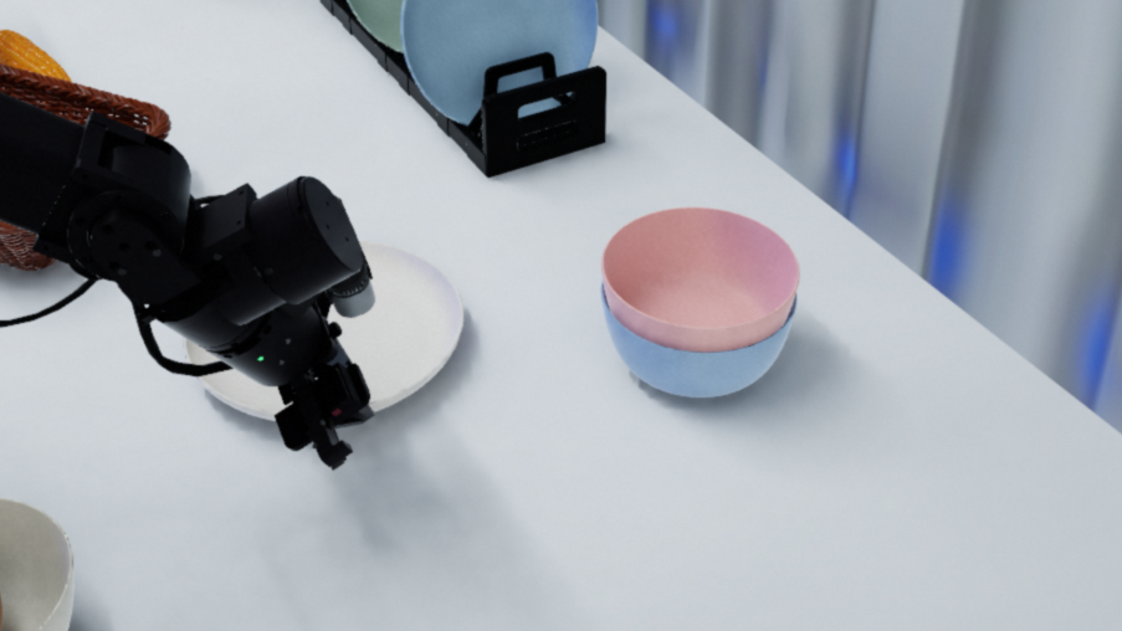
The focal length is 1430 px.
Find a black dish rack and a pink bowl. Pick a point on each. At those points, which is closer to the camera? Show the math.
Black dish rack: at (505, 153), depth ≈ 126.7 cm
Pink bowl: at (732, 271), depth ≈ 108.4 cm
Comparison: 108.4 < 126.7
Closer: pink bowl
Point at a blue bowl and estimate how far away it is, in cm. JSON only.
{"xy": [711, 383], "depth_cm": 99.1}
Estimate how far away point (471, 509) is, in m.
0.933
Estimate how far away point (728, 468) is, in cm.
96.5
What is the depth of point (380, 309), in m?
1.106
